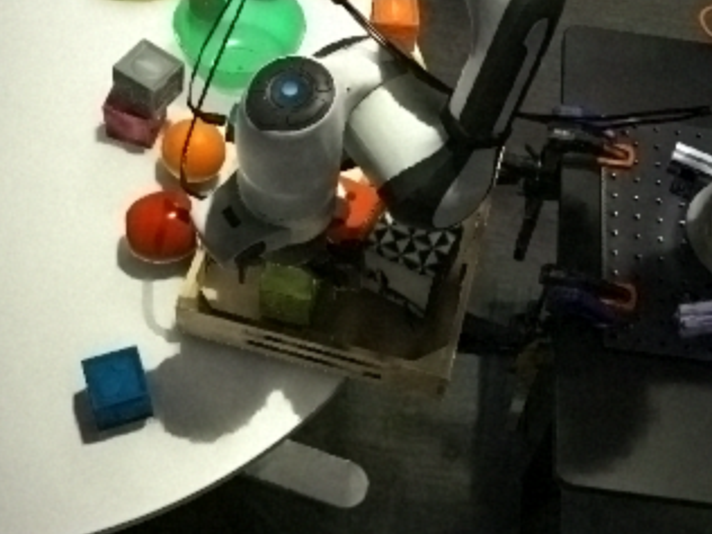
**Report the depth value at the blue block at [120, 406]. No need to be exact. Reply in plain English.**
Depth: 1.2 m.

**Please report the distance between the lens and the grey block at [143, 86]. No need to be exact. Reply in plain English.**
Roughly 1.3 m from the viewpoint.

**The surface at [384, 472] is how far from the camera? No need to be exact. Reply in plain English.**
I'd say 2.0 m.

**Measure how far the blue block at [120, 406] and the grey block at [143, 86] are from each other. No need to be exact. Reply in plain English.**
approx 0.3 m

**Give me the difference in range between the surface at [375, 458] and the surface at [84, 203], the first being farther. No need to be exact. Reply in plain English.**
About 0.7 m.

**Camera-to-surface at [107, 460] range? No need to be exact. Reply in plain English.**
It's 1.2 m away.

